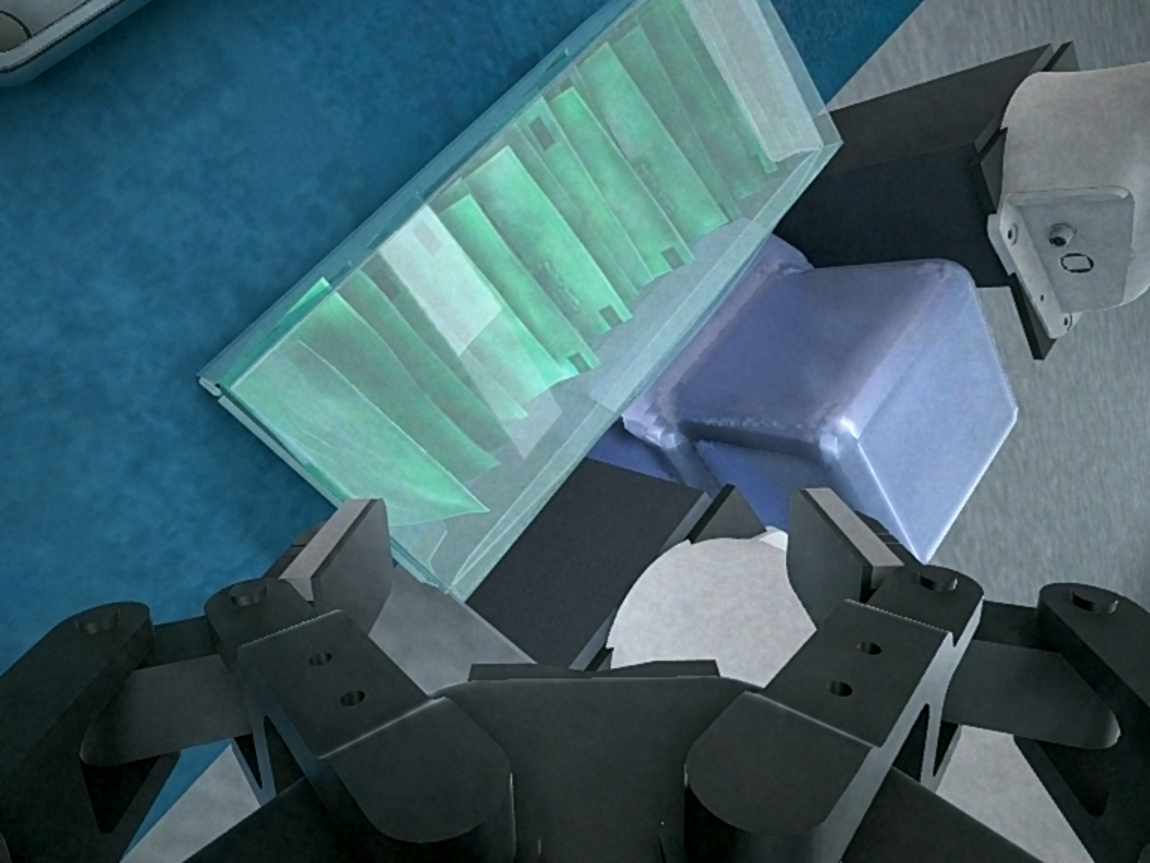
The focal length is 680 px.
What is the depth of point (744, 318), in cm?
61.3
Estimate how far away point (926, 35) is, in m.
1.632
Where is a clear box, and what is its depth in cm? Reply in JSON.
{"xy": [427, 391], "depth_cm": 20.2}
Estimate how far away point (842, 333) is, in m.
0.514
